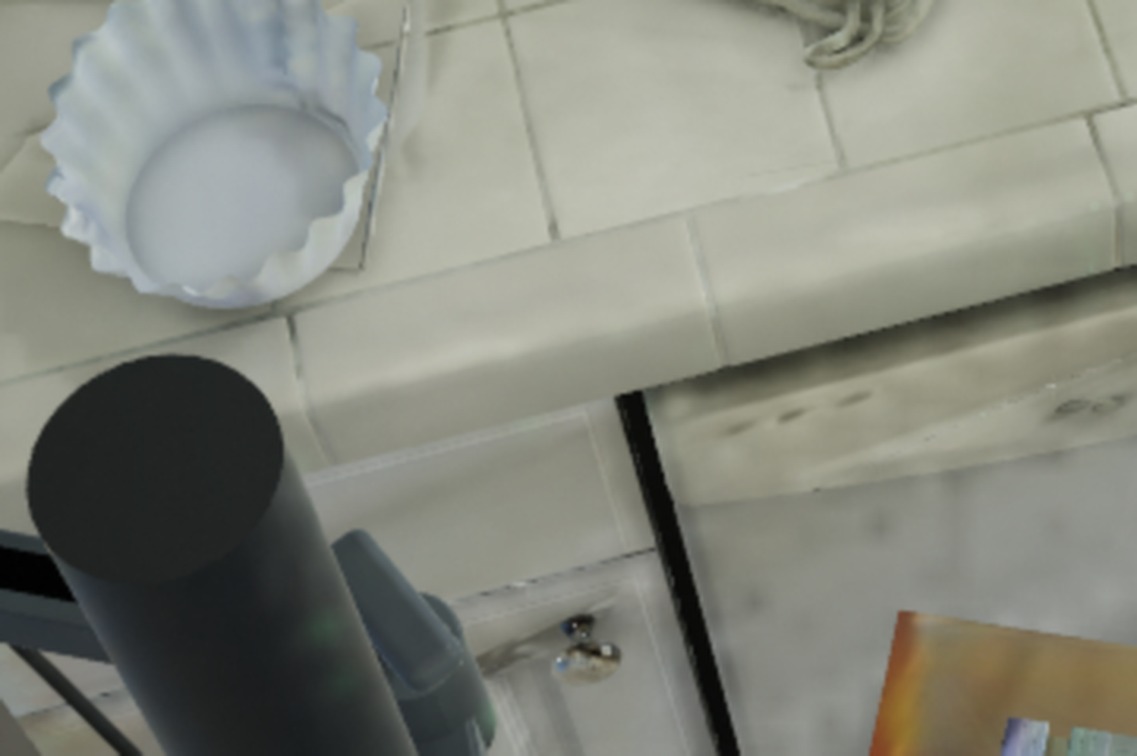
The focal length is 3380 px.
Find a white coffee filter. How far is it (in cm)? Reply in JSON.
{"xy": [140, 159], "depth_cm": 131.7}
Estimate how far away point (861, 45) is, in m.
1.32
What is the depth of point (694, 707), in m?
1.59
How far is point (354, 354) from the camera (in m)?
1.27
